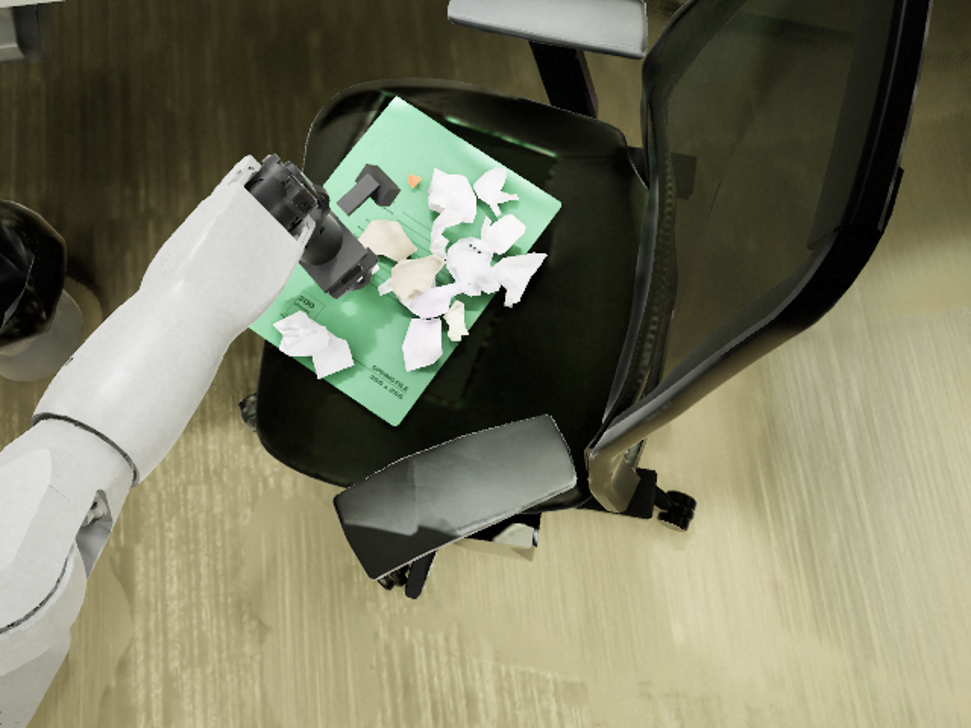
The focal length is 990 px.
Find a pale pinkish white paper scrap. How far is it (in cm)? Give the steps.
Location: (421, 338)
Opposite edges: (421, 320), (421, 366)
Span in the image = 366 − 320 = 46 px
Real span ≈ 5.7 cm
Distance = focal length × real span / span in the image = 990 × 5.7 / 46 = 122.7 cm
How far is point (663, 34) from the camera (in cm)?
104.0
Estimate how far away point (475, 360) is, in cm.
116.6
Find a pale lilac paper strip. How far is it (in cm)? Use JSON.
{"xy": [428, 307], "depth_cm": 115.9}
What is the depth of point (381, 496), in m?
0.964
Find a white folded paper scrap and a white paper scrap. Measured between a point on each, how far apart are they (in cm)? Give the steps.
White folded paper scrap: pixel (336, 360), depth ≈ 114.6 cm
White paper scrap: pixel (465, 263), depth ≈ 117.1 cm
Gap in the image plane ≈ 18.9 cm
Depth gap = 117.1 − 114.6 = 2.5 cm
Total distance = √(gap in the image plane² + depth gap²) = √(18.9² + 2.5²) = 19.1 cm
